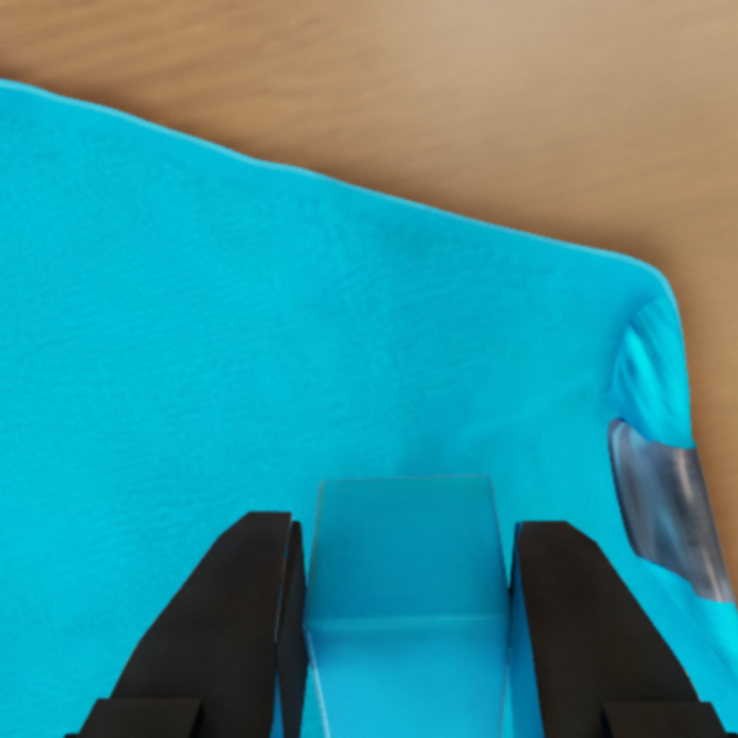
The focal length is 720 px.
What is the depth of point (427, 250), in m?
0.162
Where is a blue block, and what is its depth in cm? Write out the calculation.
Location: (443, 668)
Edge pixels: (304, 606), (510, 606)
Apparent size = 510 - 304 = 206 px
Real size ≈ 3.0 cm
Depth = focal length · real size / apparent size = 720 · 3.0 / 206 = 10.5 cm
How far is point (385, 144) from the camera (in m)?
0.163
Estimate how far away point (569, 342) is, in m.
0.169
